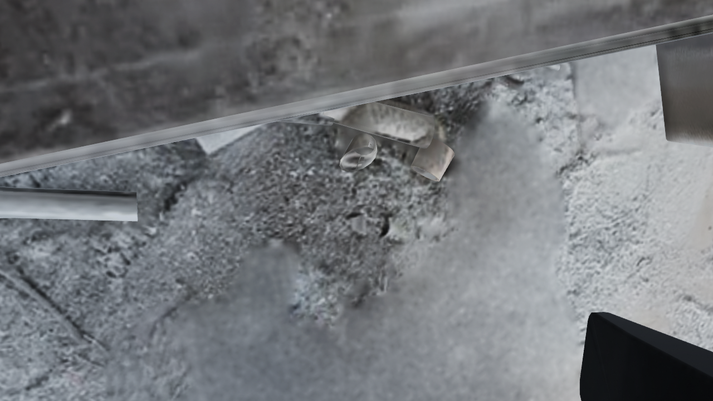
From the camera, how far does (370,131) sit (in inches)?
36.77

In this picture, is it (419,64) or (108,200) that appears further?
(108,200)

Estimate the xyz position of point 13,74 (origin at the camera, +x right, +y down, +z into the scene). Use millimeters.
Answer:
(-97, -36, 229)

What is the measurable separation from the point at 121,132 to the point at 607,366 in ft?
0.554

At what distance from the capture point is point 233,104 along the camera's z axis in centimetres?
24.1

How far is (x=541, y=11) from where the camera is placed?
25.4 centimetres

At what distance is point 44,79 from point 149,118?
0.101 ft

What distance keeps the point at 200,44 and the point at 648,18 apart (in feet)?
0.468

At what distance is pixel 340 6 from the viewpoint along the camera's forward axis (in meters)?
0.243

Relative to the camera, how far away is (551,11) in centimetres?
25.5

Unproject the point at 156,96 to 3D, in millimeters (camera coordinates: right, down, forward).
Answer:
(-58, -30, 237)

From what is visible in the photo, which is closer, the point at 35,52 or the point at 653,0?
the point at 35,52

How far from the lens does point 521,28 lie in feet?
0.833

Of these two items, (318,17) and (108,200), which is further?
(108,200)

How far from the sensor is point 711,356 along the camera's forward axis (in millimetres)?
89

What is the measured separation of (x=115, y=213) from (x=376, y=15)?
71.8 centimetres

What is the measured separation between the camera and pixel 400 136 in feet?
3.092
